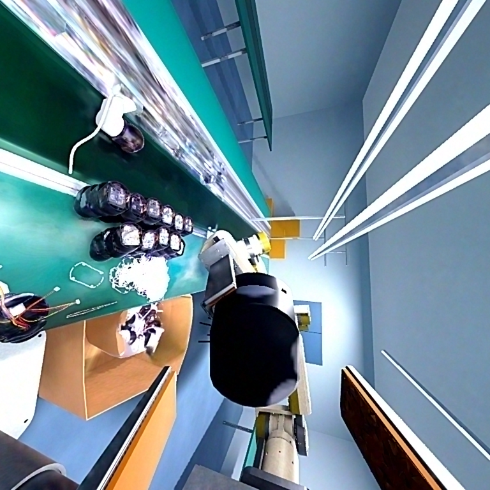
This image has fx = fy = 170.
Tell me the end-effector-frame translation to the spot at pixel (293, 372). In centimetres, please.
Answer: You'd move 2.7 cm right, 1.3 cm down and 3.0 cm forward.
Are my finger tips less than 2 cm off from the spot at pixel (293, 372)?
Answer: No.
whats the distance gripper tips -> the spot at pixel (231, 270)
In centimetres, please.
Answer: 8.4 cm, roughly.
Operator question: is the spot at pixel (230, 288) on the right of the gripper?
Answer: No.
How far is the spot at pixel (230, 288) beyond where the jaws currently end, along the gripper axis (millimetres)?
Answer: Estimated 39 mm.
